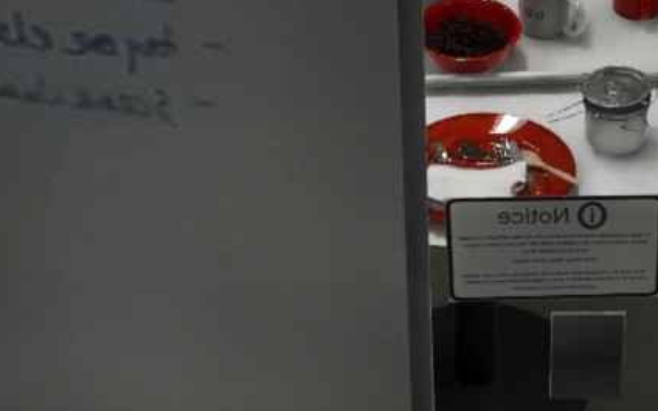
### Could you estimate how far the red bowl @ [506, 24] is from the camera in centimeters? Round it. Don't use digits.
Three hundred seven centimetres.

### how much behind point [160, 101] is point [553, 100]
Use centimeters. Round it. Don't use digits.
One hundred twenty centimetres.

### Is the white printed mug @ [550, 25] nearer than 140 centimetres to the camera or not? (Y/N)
N.

